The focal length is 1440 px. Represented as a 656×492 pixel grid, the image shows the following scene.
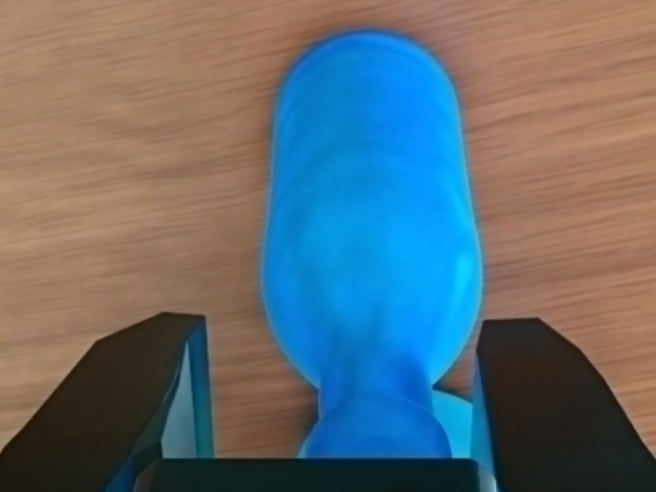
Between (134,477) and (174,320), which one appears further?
(174,320)

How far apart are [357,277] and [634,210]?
0.099 m

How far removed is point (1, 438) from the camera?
29.9 centimetres

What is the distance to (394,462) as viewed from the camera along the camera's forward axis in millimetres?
111

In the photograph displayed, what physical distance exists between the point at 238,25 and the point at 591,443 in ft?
0.412

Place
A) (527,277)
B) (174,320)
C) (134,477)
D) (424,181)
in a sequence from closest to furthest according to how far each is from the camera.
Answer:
(134,477) < (174,320) < (424,181) < (527,277)

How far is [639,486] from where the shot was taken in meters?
0.146

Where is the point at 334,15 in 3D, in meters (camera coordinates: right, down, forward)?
(0.001, -0.040, 0.252)

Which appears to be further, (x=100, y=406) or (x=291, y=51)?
(x=291, y=51)

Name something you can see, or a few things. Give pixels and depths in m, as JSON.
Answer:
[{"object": "blue bottle", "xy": [370, 125], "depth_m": 0.216}]

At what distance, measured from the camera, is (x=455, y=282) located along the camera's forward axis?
194mm

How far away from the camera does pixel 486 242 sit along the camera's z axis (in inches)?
10.79

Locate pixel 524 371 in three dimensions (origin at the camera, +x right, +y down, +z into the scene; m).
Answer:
(0.023, 0.014, 0.165)

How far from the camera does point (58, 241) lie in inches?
10.83

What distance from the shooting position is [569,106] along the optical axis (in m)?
0.260

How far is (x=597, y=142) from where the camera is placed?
263 mm

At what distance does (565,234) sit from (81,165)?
0.092 metres

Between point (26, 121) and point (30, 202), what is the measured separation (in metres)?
0.017
